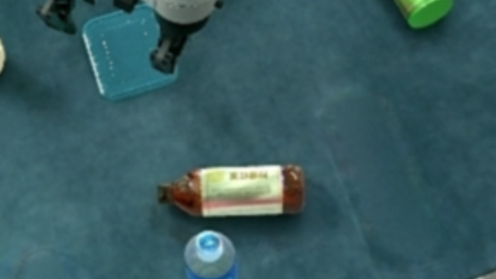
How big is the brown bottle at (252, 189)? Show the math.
Physical size ~ 17.4 cm
Opposite edges: (174, 193), (304, 188)
Apparent size = sqrt((304 - 174)**2 + (193 - 188)**2) = 130 px
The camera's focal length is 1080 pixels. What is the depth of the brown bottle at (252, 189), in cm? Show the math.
Depth = focal length * physical size / apparent size = 1080 * 17.4 / 130 = 144.6 cm
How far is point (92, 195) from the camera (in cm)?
152.2
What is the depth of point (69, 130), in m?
1.571
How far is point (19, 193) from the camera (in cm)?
153.6
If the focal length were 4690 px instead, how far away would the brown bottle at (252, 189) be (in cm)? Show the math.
Depth = focal length * physical size / apparent size = 4690 * 17.4 / 130 = 627.7 cm
